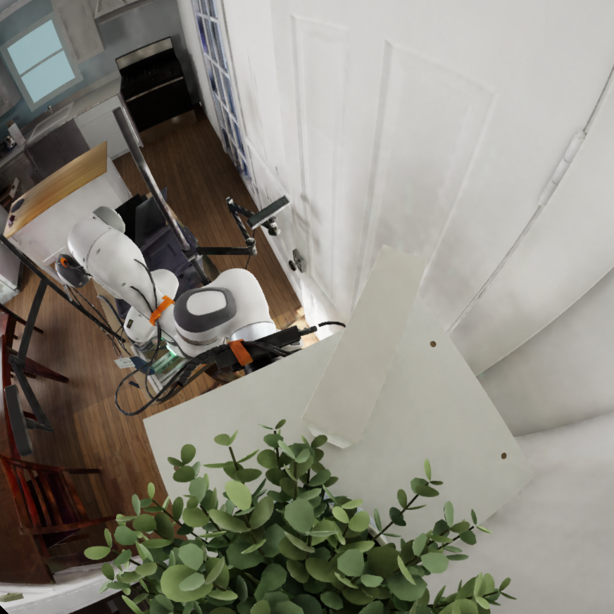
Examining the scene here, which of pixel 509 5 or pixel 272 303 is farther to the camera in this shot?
pixel 272 303

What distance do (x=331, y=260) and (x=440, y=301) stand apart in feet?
1.794

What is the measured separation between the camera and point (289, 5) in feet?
1.523

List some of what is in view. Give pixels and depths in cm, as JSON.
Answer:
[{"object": "chair", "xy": [62, 498], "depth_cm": 122.3}, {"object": "potted plant", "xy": [273, 598], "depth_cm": 8.8}]

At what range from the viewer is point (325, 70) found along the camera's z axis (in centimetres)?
53.1

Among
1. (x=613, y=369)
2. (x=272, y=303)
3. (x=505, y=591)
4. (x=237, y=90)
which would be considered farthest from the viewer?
(x=272, y=303)

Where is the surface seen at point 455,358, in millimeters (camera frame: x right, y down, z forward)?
(188, 68, 365)

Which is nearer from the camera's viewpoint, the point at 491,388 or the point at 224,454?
the point at 224,454

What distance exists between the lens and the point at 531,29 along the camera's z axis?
0.169 meters

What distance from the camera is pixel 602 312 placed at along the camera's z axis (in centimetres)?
26.7

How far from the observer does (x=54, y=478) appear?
1275 millimetres

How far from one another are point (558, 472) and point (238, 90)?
2010 mm

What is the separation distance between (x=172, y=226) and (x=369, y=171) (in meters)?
0.700

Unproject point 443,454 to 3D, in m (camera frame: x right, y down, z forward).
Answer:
(0.157, 0.175, 0.313)

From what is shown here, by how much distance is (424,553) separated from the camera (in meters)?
0.099

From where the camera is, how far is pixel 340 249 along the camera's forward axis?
973 millimetres

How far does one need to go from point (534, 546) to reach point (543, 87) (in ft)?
1.570

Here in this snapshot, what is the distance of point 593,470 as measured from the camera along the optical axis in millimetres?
212
